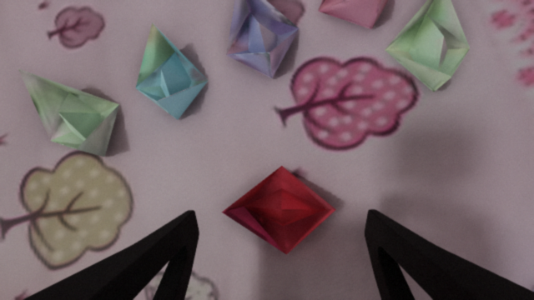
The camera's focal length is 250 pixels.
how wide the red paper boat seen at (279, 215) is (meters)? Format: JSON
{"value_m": 0.043}
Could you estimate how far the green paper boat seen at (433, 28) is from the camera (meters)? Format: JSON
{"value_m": 0.151}
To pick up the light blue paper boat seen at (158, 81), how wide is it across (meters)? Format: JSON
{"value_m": 0.043}
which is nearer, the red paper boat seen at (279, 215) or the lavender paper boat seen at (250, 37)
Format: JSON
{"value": "red paper boat"}
